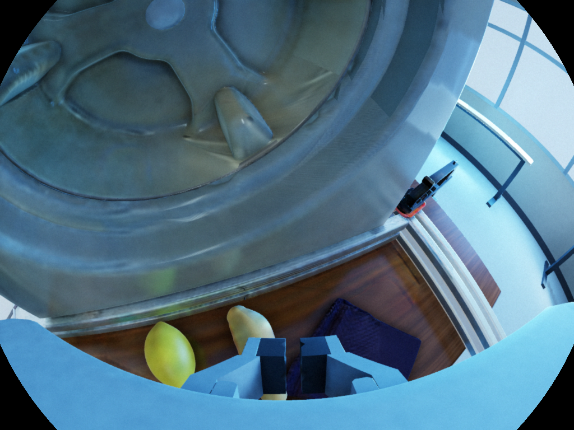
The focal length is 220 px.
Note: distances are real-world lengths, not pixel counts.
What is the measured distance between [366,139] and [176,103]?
6.27 inches

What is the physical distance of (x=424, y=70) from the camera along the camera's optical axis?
84 millimetres

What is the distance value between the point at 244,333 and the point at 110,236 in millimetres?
116

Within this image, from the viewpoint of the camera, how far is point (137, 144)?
15.0 cm

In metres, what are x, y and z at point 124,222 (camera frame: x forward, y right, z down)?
(0.110, -0.102, 0.005)

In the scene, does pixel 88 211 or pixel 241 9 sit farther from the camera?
pixel 241 9

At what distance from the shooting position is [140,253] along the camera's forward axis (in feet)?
0.36

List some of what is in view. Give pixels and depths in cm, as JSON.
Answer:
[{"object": "washing machine", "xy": [321, 162], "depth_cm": 13.3}, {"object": "yellow lemon", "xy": [175, 364], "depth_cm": 11.4}]

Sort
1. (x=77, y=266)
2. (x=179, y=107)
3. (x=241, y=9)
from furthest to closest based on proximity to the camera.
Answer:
(x=179, y=107) > (x=241, y=9) > (x=77, y=266)

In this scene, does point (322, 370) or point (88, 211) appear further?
point (88, 211)

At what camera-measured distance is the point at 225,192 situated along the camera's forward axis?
0.438 feet

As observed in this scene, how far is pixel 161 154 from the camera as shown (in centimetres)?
15.2

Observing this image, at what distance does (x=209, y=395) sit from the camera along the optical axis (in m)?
0.03

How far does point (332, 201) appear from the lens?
0.14 m

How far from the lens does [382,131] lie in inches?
4.39

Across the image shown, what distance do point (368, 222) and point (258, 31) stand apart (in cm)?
19.9

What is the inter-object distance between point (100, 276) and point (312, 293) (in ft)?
0.60

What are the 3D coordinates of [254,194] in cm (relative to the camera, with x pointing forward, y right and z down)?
(14.2, -2.1, -1.4)
